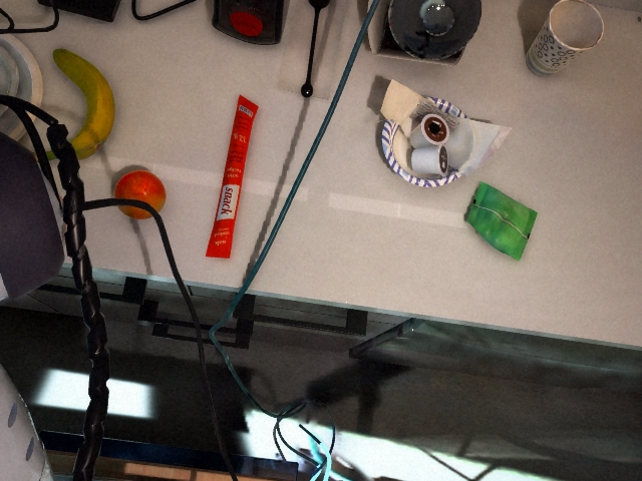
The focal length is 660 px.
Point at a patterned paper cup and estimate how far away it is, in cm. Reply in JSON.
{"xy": [565, 31], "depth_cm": 107.9}
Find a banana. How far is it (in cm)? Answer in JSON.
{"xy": [68, 65], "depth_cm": 97.5}
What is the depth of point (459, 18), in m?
0.929
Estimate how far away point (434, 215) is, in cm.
102.3
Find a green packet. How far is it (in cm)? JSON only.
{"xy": [515, 217], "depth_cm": 101.2}
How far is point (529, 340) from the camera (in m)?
1.072
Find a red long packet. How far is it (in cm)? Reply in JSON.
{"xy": [216, 243], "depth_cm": 96.1}
